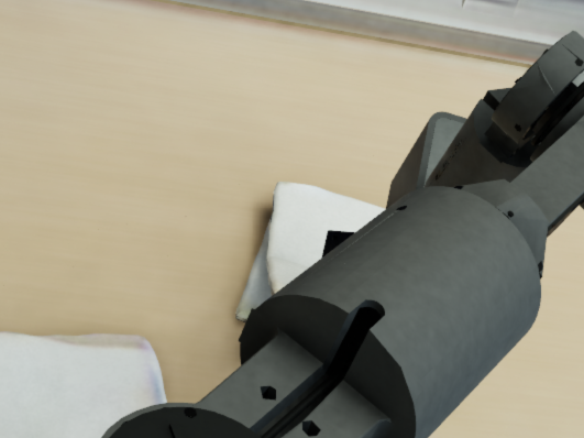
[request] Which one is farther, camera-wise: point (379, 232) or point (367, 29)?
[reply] In this photo, of point (379, 232) and point (367, 29), the more distant one is point (367, 29).
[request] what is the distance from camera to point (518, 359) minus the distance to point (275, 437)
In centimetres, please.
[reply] The depth offset of point (518, 359) relative to point (275, 437) is 54.3 cm.
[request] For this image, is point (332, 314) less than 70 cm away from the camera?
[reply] Yes
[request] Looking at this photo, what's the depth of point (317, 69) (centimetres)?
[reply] The camera's distance to point (317, 69) comes out to 111.7 cm.
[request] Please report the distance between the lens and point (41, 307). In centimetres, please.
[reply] The distance from the camera to point (41, 307) is 85.9 cm.
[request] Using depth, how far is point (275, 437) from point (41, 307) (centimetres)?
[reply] The distance of point (275, 437) from point (41, 307) is about 49.0 cm.
